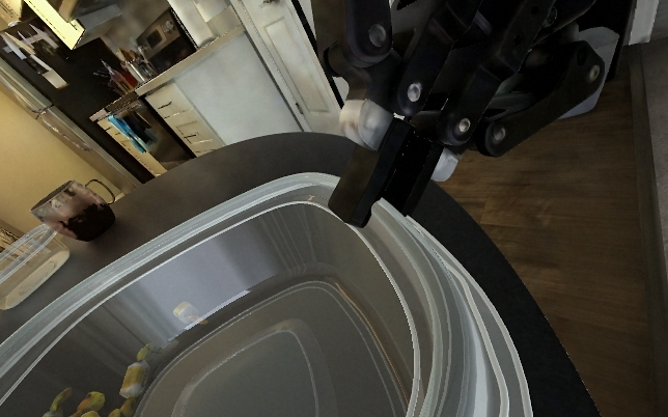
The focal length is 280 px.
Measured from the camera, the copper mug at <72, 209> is 20.1 inches away.
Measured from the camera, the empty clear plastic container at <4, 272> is 18.1 inches away.
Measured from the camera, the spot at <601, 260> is 32.3 inches away.
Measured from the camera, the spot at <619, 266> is 31.1 inches away.
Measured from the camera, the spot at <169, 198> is 21.0 inches away.
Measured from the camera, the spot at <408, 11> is 3.6 inches away.
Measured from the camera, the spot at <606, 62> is 42.6 inches away.
